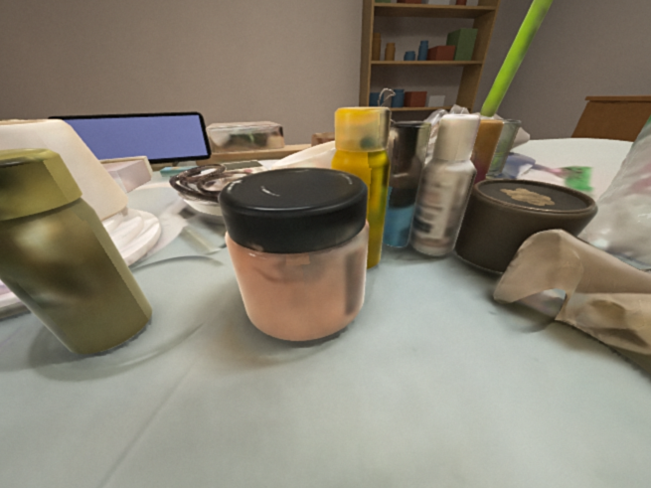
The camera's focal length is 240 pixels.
camera distance: the peach jar seen at 294,313 less than the small bottle seen at 446,194?
yes
camera distance: the beige cloth seen at 612,306 less than the bright green stick seen at 518,52?
yes
camera distance: the olive green container seen at 68,254 less than pixel 374,163?
yes
